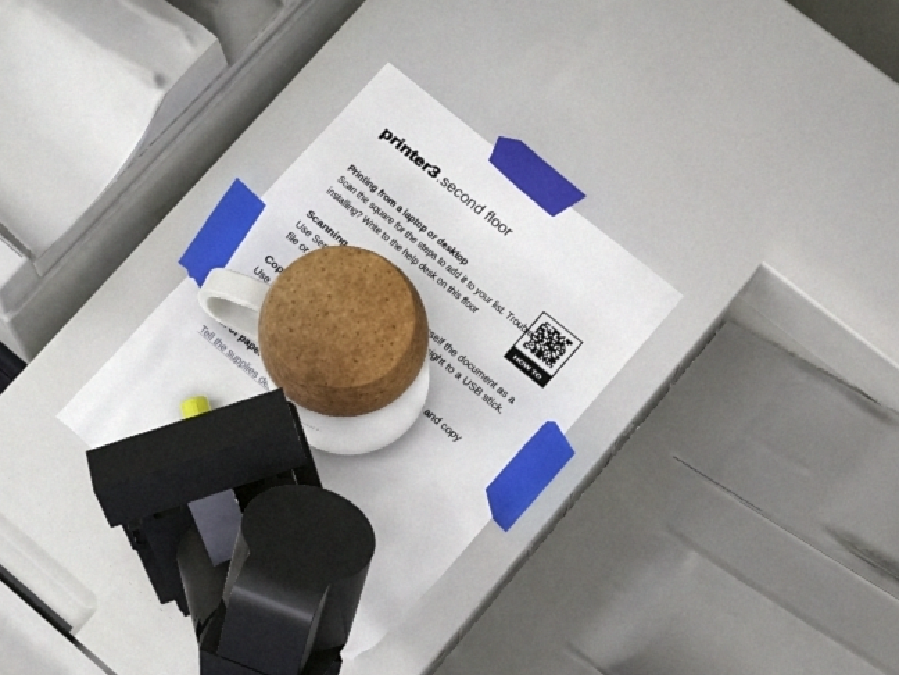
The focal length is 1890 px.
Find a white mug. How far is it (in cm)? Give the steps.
Pixel: (346, 353)
Edge pixels: (267, 383), (406, 275)
Size in pixels = sqrt((406 - 267)**2 + (383 - 275)**2) = 176 px
Real size ~ 8.9 cm
Depth = focal length * real size / size in pixels = 1890 * 8.9 / 176 = 95.6 cm
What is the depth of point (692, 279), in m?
1.06
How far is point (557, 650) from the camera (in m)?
1.08
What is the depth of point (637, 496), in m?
1.12
